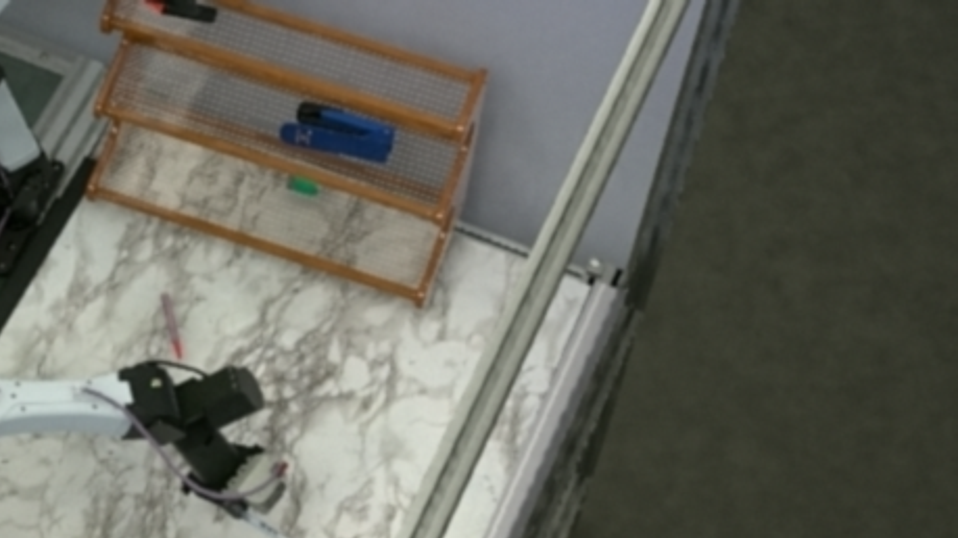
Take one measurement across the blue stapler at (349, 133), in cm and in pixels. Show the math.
Physical size ~ 13.2 cm
Opposite edges: (297, 123), (396, 142)
Size in the image = sqrt((396 - 297)**2 + (142 - 123)**2) = 101 px
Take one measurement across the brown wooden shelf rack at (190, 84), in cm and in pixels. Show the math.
Physical size ~ 50.7 cm
Opposite edges: (100, 90), (465, 192)
Size in the image = sqrt((465 - 100)**2 + (192 - 90)**2) = 379 px
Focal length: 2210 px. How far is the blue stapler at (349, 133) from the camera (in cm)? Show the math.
Depth = focal length * physical size / size in the image = 2210 * 13.2 / 101 = 288.8 cm
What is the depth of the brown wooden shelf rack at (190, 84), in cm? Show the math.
Depth = focal length * physical size / size in the image = 2210 * 50.7 / 379 = 295.6 cm
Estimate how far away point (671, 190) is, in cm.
290.2
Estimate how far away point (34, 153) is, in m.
2.89
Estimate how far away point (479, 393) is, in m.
1.72
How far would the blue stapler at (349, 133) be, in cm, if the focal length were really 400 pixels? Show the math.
Depth = focal length * physical size / size in the image = 400 * 13.2 / 101 = 52.3 cm
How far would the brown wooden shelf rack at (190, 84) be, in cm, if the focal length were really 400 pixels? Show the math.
Depth = focal length * physical size / size in the image = 400 * 50.7 / 379 = 53.5 cm
